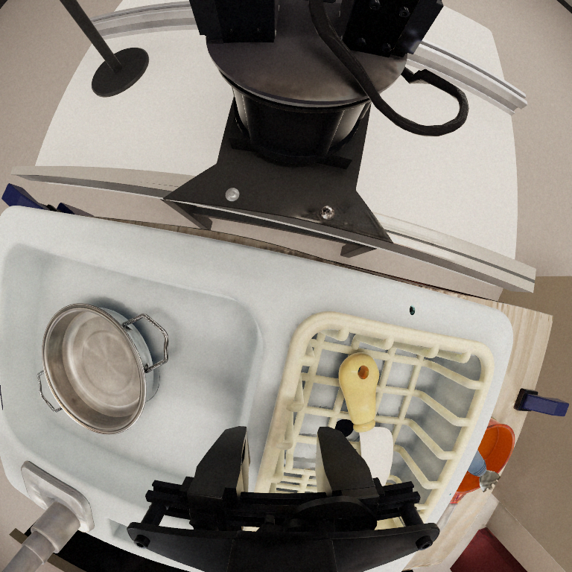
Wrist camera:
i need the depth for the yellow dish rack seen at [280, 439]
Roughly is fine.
14 centimeters
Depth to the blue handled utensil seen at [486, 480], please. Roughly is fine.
20 centimeters
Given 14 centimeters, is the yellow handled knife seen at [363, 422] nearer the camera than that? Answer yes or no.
no
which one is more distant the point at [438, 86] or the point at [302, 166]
the point at [302, 166]
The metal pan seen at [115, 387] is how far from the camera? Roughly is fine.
19 centimeters
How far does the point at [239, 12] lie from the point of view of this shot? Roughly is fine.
8 centimeters
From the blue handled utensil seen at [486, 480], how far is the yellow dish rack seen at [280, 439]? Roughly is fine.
27 centimeters
